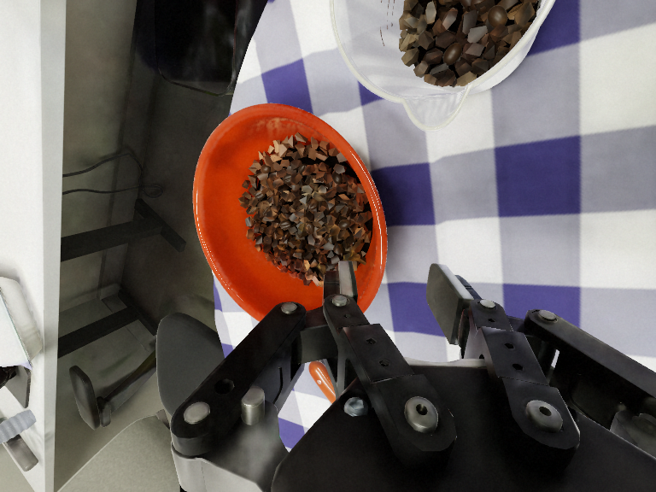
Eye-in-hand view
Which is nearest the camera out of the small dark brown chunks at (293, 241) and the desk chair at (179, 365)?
The small dark brown chunks
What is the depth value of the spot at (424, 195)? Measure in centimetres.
22.9 centimetres
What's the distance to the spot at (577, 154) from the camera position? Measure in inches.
7.1 inches
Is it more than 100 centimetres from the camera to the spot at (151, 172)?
Yes
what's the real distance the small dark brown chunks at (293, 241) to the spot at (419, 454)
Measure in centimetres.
21.7 centimetres
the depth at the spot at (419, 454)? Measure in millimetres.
64 millimetres
